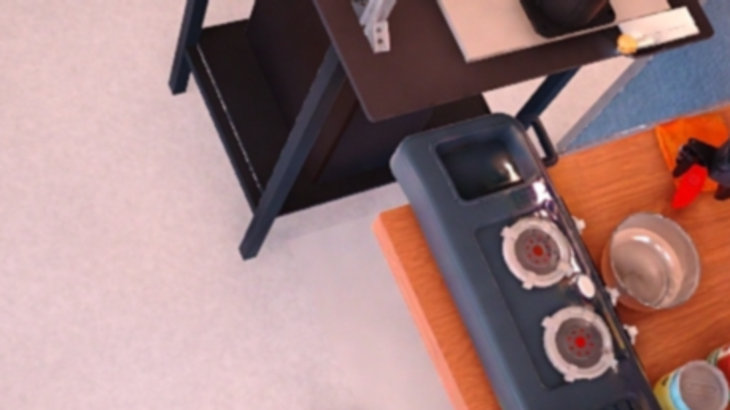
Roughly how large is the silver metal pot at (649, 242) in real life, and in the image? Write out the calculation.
Real size ≈ 11.9 cm
Edge pixels: (651, 212), (651, 311)
Apparent size = 311 - 212 = 99 px
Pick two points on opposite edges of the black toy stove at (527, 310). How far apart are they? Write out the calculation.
Real size ≈ 16.5 cm
Edge pixels: (470, 337), (600, 278)
Apparent size = √((600 - 470)² + (337 - 278)²) = 143 px
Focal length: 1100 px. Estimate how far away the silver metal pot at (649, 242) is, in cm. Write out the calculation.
Distance = focal length · real size / apparent size = 1100 · 11.9 / 99 = 132.2 cm
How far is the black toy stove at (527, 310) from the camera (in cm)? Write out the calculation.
Distance = focal length · real size / apparent size = 1100 · 16.5 / 143 = 126.9 cm
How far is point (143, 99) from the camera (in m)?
1.962
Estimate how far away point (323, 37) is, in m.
1.597
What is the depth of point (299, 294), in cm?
193.5
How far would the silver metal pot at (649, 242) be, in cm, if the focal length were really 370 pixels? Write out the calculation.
Distance = focal length · real size / apparent size = 370 · 11.9 / 99 = 44.5 cm
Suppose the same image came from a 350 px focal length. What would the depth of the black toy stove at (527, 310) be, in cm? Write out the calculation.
Distance = focal length · real size / apparent size = 350 · 16.5 / 143 = 40.4 cm
